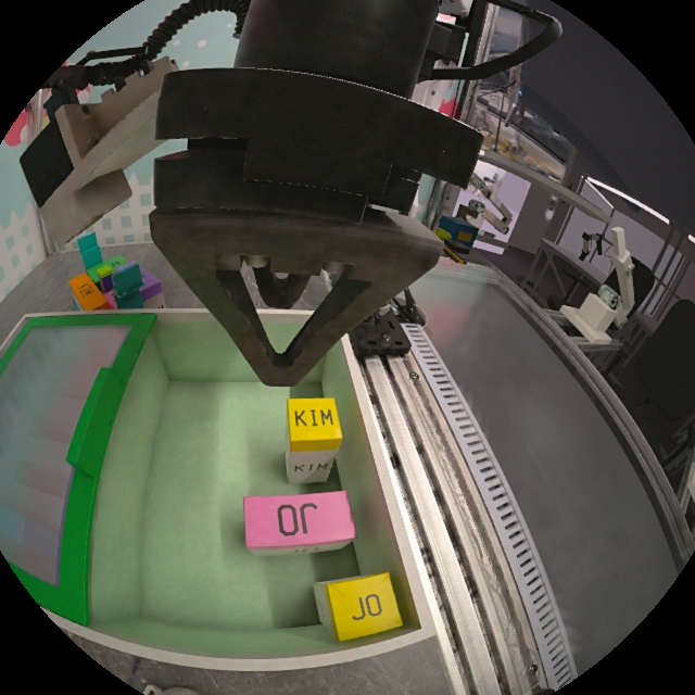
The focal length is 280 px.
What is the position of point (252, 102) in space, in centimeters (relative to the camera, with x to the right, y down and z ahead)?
(-1.5, -3.9, 3.0)

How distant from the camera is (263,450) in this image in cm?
20.8

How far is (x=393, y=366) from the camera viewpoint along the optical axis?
333 millimetres

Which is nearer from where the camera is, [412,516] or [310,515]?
[310,515]

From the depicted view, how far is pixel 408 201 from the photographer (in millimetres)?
74

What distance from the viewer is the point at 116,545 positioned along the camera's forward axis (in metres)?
0.093

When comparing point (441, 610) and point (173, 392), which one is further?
point (173, 392)

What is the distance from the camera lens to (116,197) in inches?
2.62

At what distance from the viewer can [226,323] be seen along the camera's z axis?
0.077 m

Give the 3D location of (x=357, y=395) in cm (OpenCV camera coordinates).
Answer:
(0.6, 2.9, 16.5)

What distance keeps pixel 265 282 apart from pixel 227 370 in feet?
0.444

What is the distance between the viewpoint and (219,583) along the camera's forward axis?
0.121 meters

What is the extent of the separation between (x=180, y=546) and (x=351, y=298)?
19.9cm

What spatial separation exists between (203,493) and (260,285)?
15.7 cm

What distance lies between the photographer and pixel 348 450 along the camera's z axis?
0.182 metres

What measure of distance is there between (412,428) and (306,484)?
0.132 meters

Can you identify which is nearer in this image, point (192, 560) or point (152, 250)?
point (192, 560)
